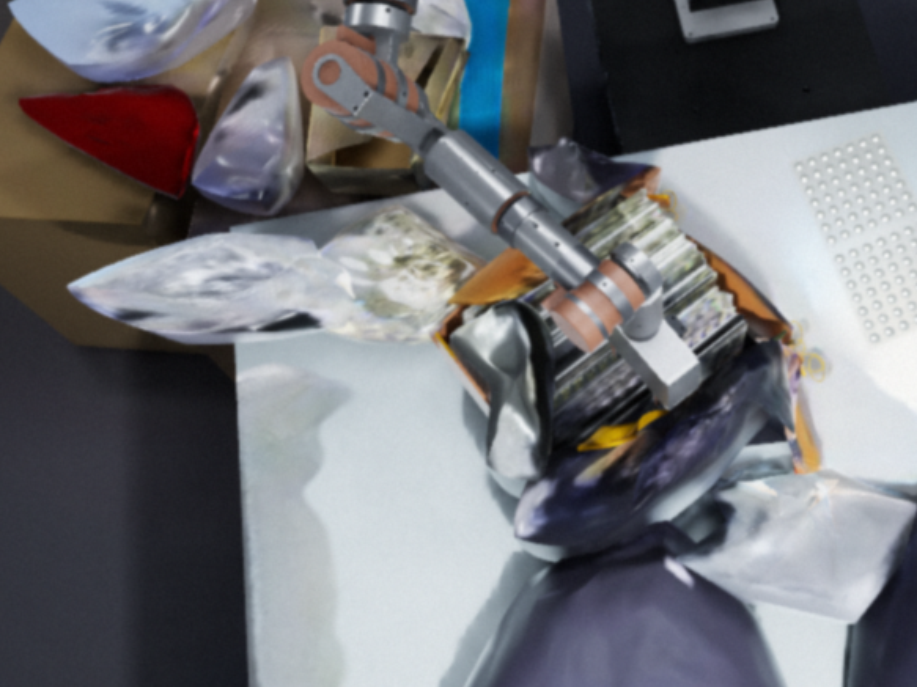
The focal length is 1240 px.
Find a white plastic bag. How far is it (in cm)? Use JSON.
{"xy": [796, 533], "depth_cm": 138.0}
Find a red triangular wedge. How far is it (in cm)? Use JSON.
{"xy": [142, 131], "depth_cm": 188.5}
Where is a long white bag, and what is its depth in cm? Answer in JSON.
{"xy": [154, 296], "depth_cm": 150.1}
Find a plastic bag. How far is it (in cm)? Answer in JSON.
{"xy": [265, 128], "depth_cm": 186.9}
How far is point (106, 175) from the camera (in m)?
1.930
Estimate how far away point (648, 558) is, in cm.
132.2
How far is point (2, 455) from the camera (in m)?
2.362
